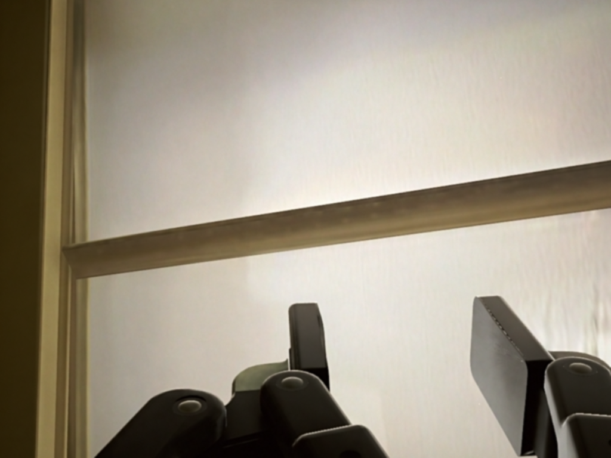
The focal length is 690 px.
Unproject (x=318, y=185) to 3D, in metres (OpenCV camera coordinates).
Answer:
(0.007, -0.024, 0.374)

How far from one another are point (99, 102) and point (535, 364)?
1.195 ft

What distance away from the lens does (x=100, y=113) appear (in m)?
0.435

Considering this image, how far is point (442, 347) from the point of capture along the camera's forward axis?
33.4 cm

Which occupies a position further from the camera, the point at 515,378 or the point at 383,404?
the point at 383,404

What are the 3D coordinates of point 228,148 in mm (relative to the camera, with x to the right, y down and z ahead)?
(-44, -46, 398)

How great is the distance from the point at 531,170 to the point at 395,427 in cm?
14.2

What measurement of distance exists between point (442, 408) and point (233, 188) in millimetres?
165

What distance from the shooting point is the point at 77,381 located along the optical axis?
0.411 meters

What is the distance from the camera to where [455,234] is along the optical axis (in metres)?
0.342

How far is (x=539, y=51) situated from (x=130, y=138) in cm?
24.0

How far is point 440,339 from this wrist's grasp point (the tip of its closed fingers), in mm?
169

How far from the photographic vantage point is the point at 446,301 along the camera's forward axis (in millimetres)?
338

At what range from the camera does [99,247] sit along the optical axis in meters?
0.408

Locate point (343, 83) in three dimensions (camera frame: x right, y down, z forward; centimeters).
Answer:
(2.1, -8.0, 37.9)

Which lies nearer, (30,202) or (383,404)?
(383,404)

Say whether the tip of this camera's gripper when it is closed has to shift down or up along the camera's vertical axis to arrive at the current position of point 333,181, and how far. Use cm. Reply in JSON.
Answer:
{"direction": "up", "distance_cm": 5.2}

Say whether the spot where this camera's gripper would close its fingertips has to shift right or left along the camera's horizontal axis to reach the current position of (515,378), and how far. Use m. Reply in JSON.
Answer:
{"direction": "right", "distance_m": 0.021}

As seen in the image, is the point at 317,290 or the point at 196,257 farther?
the point at 196,257

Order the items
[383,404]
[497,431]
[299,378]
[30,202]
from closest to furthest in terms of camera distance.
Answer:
1. [299,378]
2. [497,431]
3. [383,404]
4. [30,202]

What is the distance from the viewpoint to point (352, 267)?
35.9 centimetres

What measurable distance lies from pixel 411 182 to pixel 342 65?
0.079 metres

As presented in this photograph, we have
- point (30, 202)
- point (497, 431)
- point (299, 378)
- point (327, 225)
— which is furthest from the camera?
point (30, 202)

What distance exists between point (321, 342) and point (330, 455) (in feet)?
0.162

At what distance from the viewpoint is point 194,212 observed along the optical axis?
40.0 cm

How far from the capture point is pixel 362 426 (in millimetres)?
105

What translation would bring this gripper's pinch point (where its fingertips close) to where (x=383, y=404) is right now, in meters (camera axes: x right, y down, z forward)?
(0.016, 0.061, 0.166)
